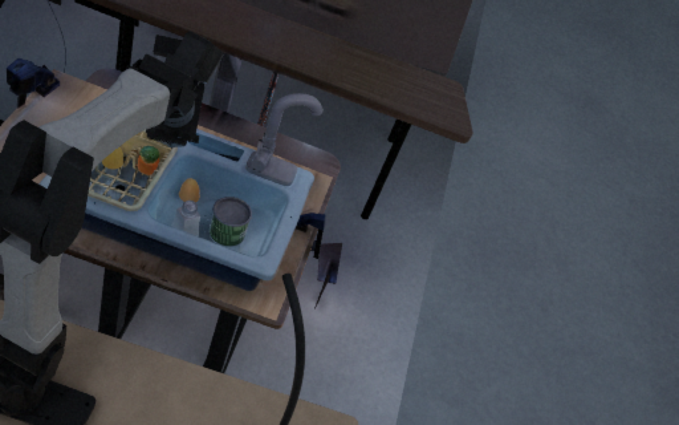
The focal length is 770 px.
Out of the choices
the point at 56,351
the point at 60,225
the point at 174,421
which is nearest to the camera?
the point at 60,225

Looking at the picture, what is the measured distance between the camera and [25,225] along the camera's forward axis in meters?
0.831

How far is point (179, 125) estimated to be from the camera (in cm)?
115.2

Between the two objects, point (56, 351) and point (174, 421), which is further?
point (174, 421)

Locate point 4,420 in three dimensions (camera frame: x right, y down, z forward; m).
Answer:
(-0.470, 0.291, 1.080)

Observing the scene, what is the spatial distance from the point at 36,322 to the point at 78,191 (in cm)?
22.4

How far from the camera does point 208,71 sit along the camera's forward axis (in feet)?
3.555

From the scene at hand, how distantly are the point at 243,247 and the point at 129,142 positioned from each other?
10.75 inches

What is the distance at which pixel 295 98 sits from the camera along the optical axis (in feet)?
4.189

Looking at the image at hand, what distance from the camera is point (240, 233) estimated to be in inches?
50.63

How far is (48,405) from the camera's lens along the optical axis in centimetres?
110.0

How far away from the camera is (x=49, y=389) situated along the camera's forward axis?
1.116 metres

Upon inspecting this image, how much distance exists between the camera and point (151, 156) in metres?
1.302

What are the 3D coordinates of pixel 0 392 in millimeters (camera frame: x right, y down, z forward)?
(-463, 246, 1052)

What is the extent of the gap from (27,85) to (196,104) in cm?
41.4

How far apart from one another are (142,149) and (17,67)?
0.305 m

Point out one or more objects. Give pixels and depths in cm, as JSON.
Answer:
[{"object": "yellow dish rack", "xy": [166, 154], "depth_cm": 132.7}, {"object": "clamp", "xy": [303, 221], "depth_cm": 139.6}, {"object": "faucet spout", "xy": [275, 125], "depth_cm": 130.6}]

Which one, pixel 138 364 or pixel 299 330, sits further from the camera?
pixel 138 364
